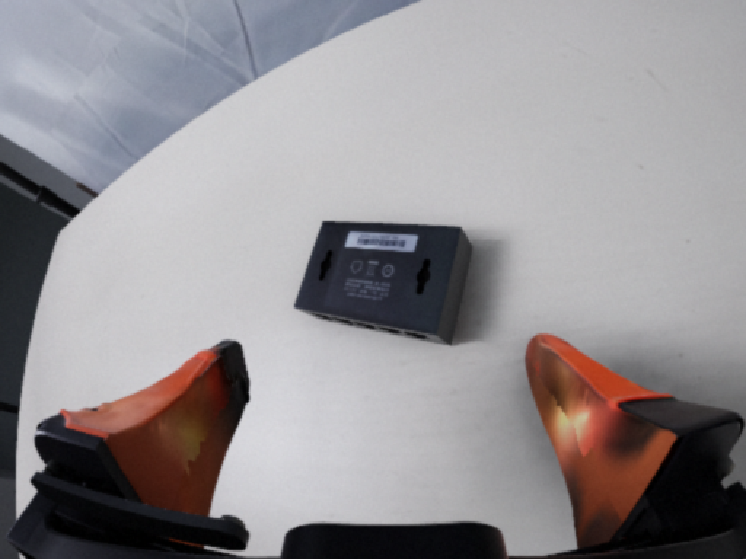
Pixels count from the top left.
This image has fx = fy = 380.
<question>Estimate how far the black network box at [395, 258] sits to the left or right of the gripper tips.</question>
<answer>0.3 cm to the right.</answer>
<question>how far sideways is the spot at pixel [171, 245] from the tool tip
a: 20.9 cm to the left
b: 20.9 cm to the right</question>
<answer>a</answer>
<question>Tell me whether the spot at pixel [166, 300] is left or right of the end effector.
a: left
b: right</question>
<answer>a</answer>
